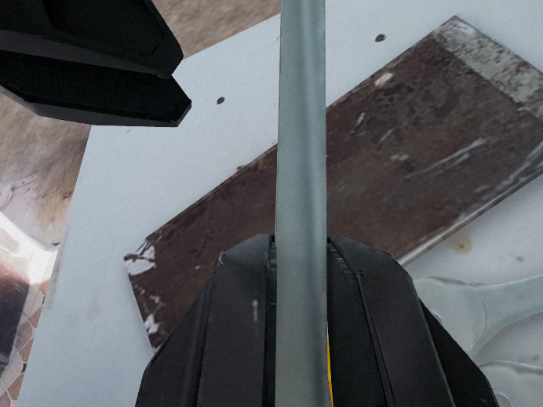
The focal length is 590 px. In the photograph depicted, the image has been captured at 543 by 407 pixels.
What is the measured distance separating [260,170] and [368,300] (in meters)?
0.225

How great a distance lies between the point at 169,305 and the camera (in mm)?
274

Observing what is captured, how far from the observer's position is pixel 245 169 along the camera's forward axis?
308mm

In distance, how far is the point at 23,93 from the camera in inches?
4.54

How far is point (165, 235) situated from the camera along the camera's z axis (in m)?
0.303

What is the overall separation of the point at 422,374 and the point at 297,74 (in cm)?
6.6

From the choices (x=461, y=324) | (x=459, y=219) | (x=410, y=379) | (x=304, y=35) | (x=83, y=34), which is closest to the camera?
(x=410, y=379)

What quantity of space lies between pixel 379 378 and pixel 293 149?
53 mm

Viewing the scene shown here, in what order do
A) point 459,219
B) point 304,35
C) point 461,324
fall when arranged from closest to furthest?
point 304,35
point 461,324
point 459,219

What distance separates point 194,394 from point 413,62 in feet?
0.834

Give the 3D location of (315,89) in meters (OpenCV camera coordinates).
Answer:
(0.008, -0.022, 0.112)

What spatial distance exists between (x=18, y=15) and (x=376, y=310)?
0.068m

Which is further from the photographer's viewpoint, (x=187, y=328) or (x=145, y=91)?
(x=145, y=91)

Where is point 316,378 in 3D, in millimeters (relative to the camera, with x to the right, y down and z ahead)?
(7, 29, 97)

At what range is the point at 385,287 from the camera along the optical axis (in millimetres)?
78

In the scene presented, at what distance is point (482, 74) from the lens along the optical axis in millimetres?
266

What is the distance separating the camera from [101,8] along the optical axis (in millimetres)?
95

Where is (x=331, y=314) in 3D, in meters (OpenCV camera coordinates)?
(0.010, 0.019, 0.099)

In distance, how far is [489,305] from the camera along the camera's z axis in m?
0.204

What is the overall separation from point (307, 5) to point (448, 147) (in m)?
0.152

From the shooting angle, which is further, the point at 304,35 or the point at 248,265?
the point at 304,35

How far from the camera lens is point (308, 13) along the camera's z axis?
11.7cm
